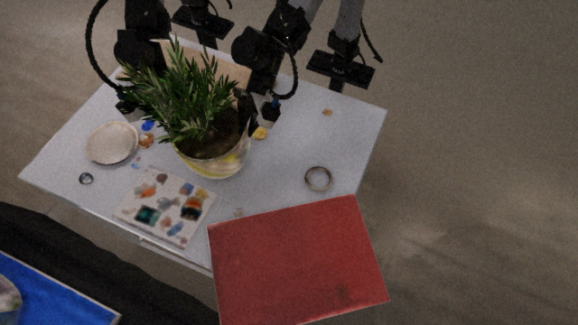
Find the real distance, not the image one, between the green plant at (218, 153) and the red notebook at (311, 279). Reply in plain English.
Straight line: 354 millimetres.

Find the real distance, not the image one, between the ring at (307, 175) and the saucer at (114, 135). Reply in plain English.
Straight line: 553 millimetres.

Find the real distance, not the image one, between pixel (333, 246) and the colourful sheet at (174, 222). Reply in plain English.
Straight line: 392 millimetres.

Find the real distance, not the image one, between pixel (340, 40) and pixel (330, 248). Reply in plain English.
Straight line: 557 millimetres.

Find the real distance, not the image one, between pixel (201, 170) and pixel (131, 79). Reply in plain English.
Straight line: 257 millimetres.

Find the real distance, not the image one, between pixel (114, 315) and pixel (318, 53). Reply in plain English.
Straight line: 907 millimetres.

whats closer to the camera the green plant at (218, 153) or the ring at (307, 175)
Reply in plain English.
The green plant is in front.

